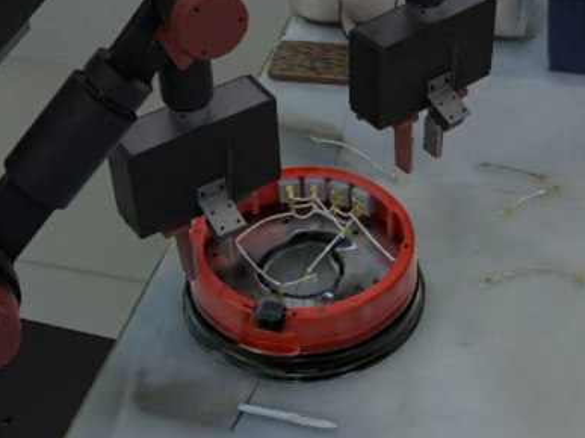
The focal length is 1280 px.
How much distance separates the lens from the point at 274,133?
3.588ft

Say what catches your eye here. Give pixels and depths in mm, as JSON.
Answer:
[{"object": "phone", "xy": [319, 59], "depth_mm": 1550}]

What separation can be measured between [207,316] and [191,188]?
169mm

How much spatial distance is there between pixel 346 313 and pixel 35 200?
1.002ft

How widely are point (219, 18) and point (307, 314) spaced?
0.330 meters

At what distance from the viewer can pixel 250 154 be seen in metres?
1.092

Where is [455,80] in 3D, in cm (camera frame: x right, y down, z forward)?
(15.3, -12.9, 120.6)

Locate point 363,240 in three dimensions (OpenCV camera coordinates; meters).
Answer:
(0.071, 0.022, 1.273)

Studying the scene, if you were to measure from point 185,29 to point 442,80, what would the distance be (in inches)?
14.11

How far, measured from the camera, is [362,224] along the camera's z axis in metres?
1.293

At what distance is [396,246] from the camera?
1.266 meters

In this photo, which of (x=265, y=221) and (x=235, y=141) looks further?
(x=265, y=221)

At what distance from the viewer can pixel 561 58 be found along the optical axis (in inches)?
59.33

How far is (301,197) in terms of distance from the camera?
4.356ft

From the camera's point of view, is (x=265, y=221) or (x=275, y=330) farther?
(x=265, y=221)

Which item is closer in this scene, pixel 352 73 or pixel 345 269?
pixel 352 73

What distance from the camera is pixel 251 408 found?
114.9 centimetres

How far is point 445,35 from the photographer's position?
1.161 meters
